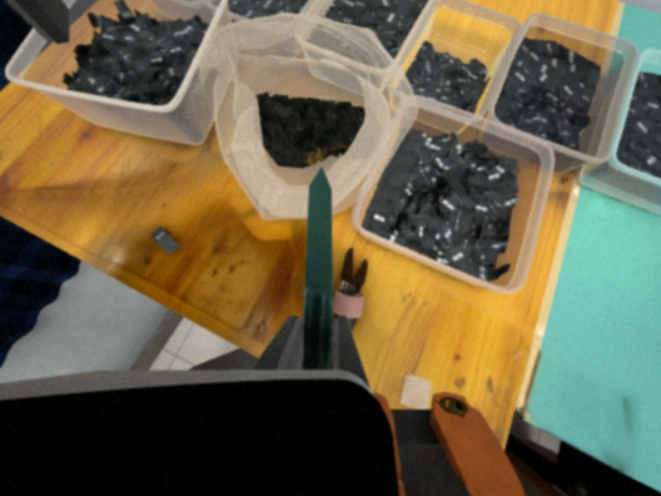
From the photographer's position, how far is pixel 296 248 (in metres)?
0.278

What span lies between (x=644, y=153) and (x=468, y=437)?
38.9 cm

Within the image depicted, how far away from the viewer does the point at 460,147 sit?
0.934ft

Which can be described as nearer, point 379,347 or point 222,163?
point 379,347

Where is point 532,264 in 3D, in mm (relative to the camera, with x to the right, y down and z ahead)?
(207, 16, 267)

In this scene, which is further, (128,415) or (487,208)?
(487,208)

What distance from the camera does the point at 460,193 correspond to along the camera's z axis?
271mm

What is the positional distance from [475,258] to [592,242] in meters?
0.139

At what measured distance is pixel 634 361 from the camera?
24.7 centimetres

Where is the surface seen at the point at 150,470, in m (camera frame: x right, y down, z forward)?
(-0.016, 0.020, 0.025)

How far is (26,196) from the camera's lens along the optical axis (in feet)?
0.986

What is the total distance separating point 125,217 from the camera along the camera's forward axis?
0.291m

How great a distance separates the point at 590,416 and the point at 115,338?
3.162 feet

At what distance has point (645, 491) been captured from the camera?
423 millimetres

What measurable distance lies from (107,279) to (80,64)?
1.606 ft

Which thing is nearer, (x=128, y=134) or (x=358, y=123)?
(x=358, y=123)

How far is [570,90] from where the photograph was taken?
29.5 centimetres
